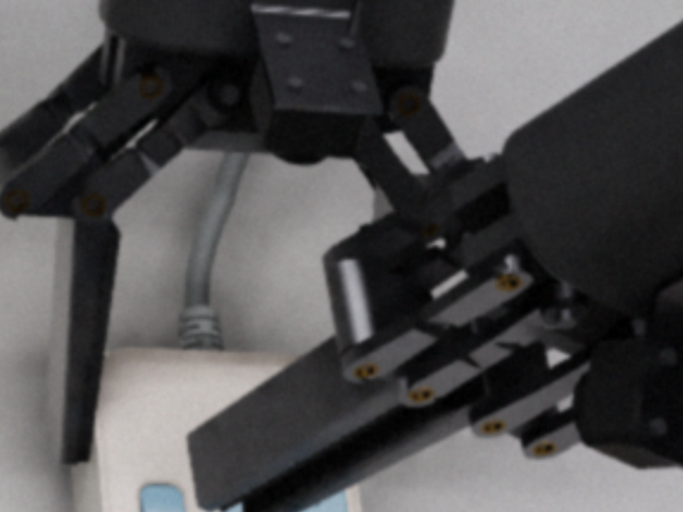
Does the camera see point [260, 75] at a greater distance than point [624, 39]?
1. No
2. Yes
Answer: 1.
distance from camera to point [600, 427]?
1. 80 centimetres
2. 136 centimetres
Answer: 1.
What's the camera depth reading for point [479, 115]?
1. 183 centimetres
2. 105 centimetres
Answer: 2.
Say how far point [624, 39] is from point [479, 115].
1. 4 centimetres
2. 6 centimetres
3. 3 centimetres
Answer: 2.
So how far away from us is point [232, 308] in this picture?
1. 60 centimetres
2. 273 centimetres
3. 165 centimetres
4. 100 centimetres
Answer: 4.
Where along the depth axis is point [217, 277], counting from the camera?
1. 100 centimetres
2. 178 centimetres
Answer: 1.
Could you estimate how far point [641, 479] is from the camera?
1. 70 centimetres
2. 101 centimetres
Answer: 2.
